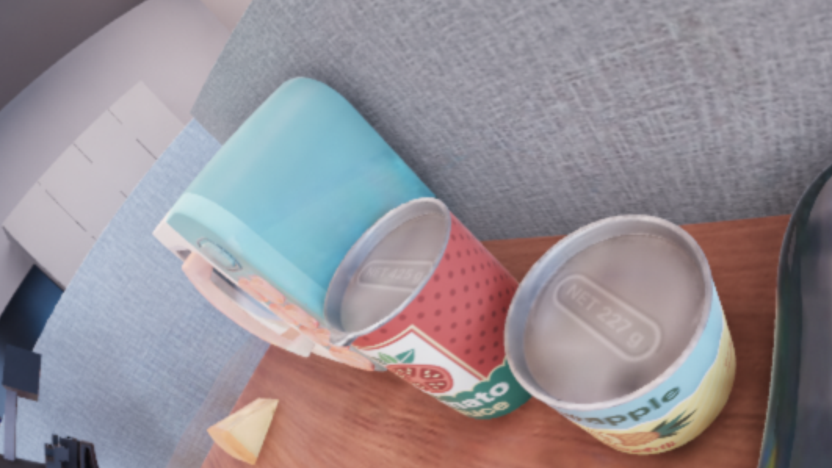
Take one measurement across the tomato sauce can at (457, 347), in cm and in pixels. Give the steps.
Actual size: about 5.9 cm
Opposite edges: (425, 392), (510, 275)
Size in pixels = sqrt((510 - 425)^2 + (392 - 275)^2) = 145 px
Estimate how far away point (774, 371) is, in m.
0.08
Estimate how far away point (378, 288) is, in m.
0.16
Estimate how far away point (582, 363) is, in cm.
11.5
